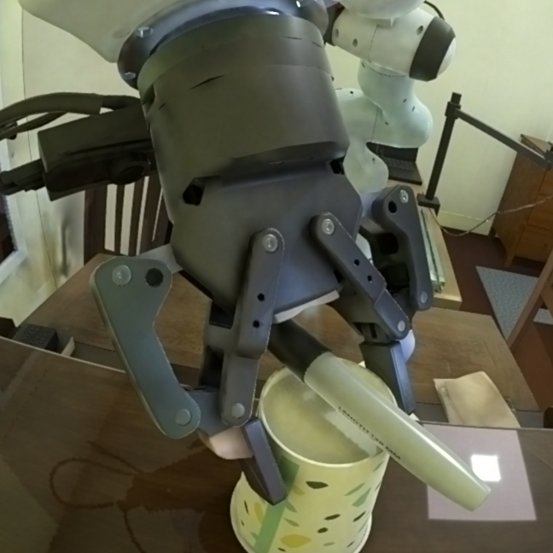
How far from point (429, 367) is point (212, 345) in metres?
0.649

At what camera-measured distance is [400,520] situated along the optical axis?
0.746 feet

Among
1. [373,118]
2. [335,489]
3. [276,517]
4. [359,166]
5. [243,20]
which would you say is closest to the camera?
[243,20]

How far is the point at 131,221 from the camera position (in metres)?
1.204

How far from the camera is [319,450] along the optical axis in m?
0.159

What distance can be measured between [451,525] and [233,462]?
0.150 meters

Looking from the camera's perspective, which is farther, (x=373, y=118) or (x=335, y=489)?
(x=373, y=118)

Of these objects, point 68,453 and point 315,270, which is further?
point 68,453

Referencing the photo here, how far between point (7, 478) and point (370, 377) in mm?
246

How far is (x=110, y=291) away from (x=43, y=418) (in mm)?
217

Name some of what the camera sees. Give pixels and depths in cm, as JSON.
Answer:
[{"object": "chair", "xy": [99, 203], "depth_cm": 122.2}, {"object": "marker pen", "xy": [341, 381], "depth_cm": 15.9}]

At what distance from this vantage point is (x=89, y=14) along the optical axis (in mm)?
101

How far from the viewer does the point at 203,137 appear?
0.124 m

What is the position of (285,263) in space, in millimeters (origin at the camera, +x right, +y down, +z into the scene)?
(3, -5, 151)

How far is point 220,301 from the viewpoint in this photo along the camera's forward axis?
0.490 feet

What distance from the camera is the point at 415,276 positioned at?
0.596ft

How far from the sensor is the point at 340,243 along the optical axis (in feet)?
0.512

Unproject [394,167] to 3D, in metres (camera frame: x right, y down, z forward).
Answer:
(0.476, -0.447, 1.631)
